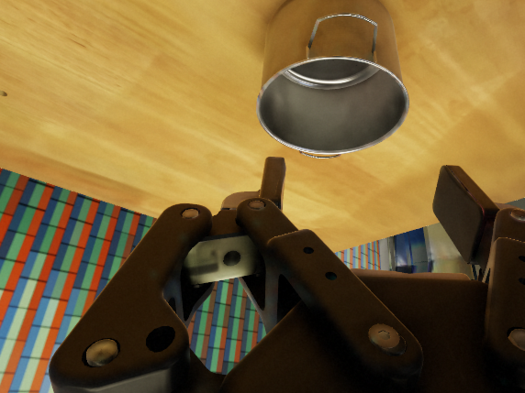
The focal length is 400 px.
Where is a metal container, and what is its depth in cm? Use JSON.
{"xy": [339, 58], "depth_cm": 21.3}
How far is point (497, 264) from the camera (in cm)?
9.2
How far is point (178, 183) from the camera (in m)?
0.487
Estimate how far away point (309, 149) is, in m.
0.291
